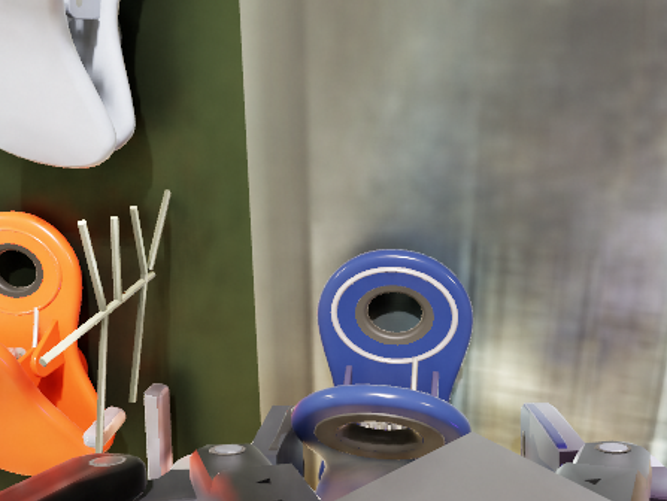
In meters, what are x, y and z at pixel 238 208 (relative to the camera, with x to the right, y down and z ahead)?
(-0.021, -0.010, 0.197)

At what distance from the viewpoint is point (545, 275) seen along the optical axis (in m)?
0.183

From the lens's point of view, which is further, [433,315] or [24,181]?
[24,181]

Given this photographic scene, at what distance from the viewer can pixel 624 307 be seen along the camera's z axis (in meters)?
0.180

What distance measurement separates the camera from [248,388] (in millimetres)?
220

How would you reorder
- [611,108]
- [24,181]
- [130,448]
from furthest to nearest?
[130,448] > [24,181] > [611,108]

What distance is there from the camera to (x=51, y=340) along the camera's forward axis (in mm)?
217

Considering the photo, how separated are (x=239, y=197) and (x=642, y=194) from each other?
0.283 ft

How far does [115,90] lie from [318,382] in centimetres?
8.3

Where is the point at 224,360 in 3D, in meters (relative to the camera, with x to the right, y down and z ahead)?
(-0.027, 0.027, 0.218)

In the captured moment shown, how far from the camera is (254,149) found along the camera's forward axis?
0.622 ft

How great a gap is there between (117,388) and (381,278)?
0.088 meters

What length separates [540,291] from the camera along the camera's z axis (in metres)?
0.185

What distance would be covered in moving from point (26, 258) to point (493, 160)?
0.123 m

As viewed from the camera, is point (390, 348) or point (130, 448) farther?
point (130, 448)

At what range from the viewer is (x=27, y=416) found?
8.31 inches

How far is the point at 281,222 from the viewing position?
0.196 meters

